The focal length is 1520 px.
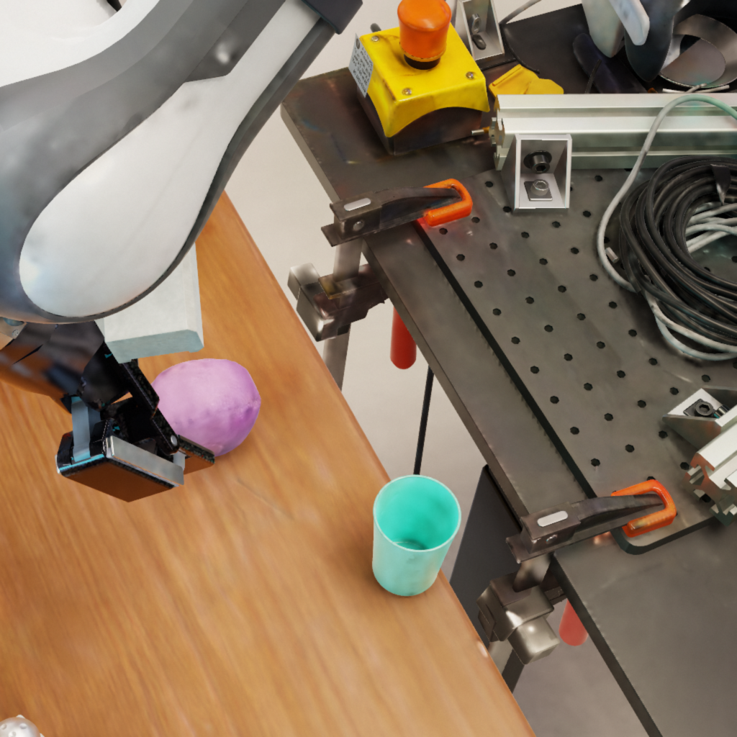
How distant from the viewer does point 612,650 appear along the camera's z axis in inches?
34.92

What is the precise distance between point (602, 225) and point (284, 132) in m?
1.132

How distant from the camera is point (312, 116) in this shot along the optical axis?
3.647 feet

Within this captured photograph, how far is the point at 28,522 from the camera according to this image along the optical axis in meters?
0.891

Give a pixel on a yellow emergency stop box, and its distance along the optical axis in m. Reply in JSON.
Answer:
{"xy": [424, 54], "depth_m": 1.050}

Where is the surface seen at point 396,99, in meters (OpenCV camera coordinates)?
(0.019, -0.186, 1.050)

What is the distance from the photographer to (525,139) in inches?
41.13

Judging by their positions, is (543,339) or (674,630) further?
(543,339)

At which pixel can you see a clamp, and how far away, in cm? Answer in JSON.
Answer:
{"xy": [512, 605], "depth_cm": 93.5}

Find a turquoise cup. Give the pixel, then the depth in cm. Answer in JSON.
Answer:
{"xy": [399, 566], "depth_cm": 84.8}

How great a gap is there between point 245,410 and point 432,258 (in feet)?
0.704

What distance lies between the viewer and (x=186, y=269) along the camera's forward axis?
60.8 cm

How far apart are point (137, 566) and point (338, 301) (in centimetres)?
27.7

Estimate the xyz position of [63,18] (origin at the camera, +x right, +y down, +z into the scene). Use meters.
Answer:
(-0.098, -0.113, 0.489)

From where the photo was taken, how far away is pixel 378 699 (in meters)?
0.847

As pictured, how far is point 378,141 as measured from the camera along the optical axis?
1.103 meters

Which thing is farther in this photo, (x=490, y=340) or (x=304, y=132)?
(x=304, y=132)

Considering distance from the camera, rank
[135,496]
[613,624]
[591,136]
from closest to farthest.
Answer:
[135,496] → [613,624] → [591,136]

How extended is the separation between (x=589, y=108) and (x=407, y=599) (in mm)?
391

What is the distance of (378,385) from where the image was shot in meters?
1.891

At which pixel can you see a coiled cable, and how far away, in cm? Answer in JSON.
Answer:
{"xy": [640, 160], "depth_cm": 105.3}
